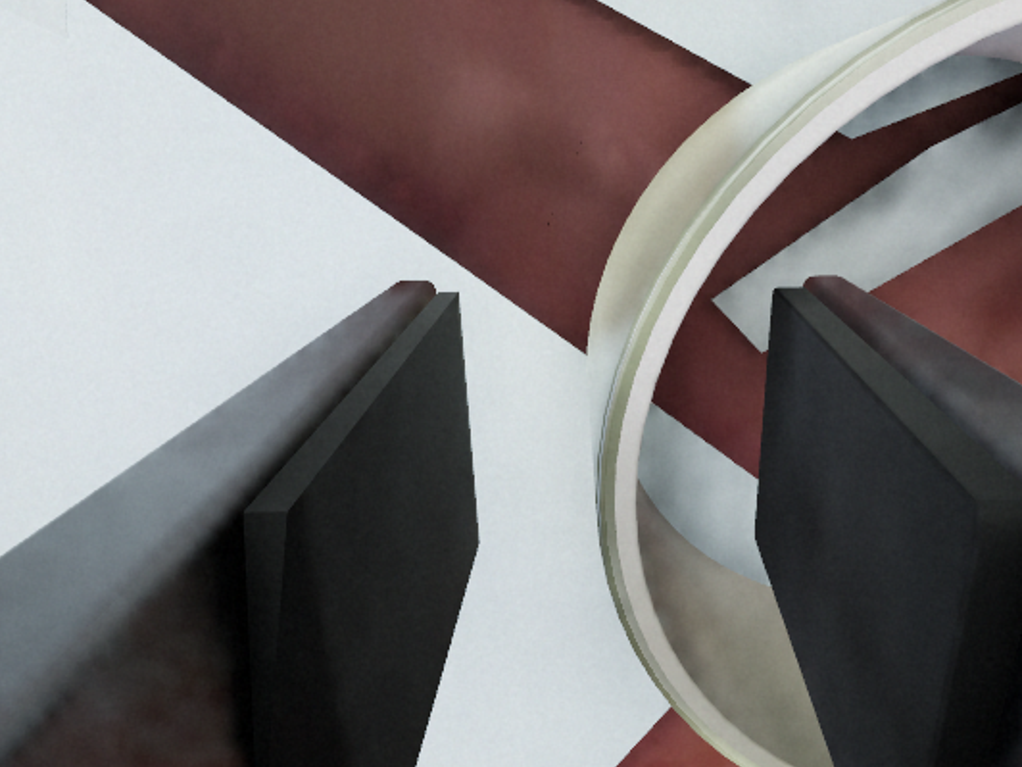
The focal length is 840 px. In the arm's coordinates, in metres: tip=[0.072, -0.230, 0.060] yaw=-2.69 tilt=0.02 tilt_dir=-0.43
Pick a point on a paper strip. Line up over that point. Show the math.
Paper strip: pixel (963, 183)
Going straight down, the gripper lands at: (618, 376)
Offset right in the image ~ 0.045 m
Offset up in the image ~ 0.022 m
Image right, in the arm's axes = (cos(yaw), sin(yaw)) = (cos(-2.69), sin(-2.69)) = (-0.900, -0.436)
Image up, in the arm's axes = (-sin(yaw), cos(yaw)) = (0.436, -0.900)
Move = offset right * image right + offset up * image up = 0.045 * (-0.900, -0.436) + 0.022 * (0.436, -0.900) = (-0.031, -0.039) m
New position = tip + move = (0.072, -0.230) + (-0.031, -0.039) = (0.041, -0.269) m
Length of the move = sqrt((-0.031)**2 + (-0.039)**2) = 0.050 m
Lined up already (within 0.02 m)? 0.050 >= 0.02, so no
